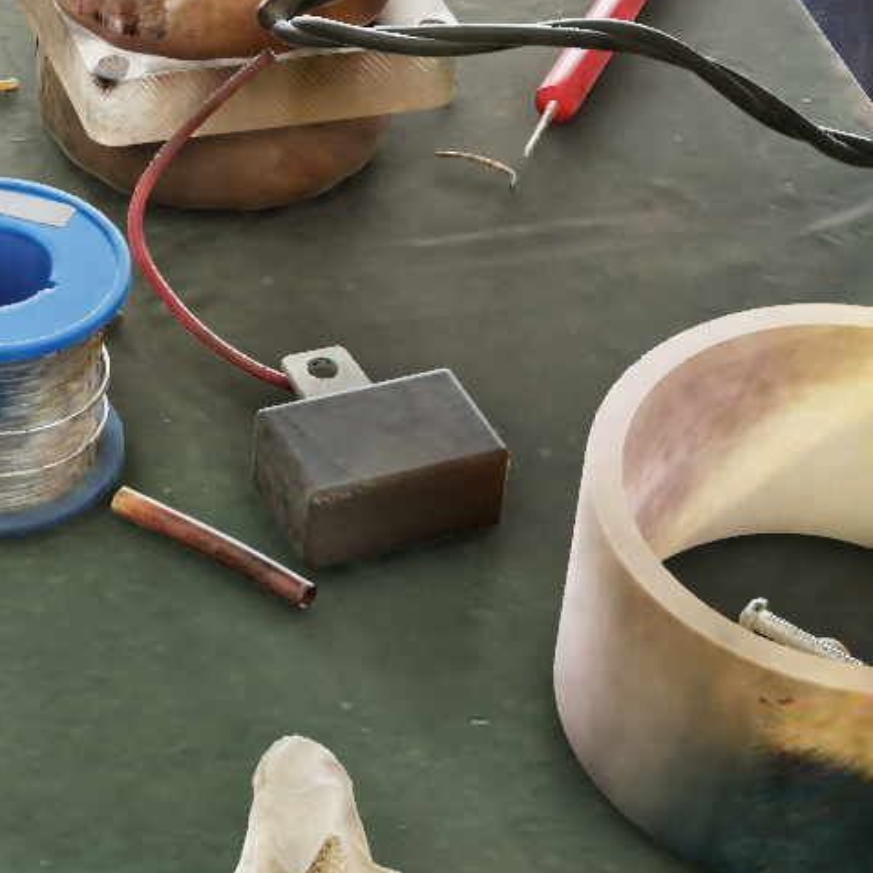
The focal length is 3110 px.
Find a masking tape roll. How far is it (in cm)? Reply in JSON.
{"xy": [658, 716], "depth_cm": 46.1}
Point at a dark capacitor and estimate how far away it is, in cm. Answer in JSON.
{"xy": [433, 453], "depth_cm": 51.9}
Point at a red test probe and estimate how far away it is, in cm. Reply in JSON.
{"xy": [561, 92], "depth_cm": 62.0}
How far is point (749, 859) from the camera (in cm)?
46.7
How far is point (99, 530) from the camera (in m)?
0.528
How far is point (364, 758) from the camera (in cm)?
48.9
